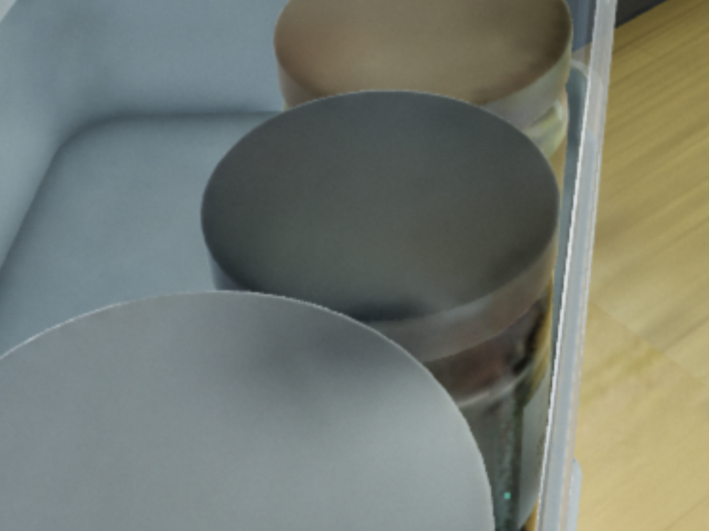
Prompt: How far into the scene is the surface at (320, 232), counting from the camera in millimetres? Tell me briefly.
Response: Around 203 mm.

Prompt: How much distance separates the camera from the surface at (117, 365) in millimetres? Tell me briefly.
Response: I'd estimate 170 mm.

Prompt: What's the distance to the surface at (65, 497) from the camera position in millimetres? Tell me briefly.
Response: Roughly 155 mm from the viewpoint.

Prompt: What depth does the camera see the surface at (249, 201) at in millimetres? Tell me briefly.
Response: Estimated at 210 mm.

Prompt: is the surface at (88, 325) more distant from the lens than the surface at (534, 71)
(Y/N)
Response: N

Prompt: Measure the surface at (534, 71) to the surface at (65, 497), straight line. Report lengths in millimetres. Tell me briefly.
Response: ~138 mm

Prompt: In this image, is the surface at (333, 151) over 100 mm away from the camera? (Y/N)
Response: Y

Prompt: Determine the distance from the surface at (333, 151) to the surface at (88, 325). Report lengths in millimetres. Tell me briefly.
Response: 63 mm or so.

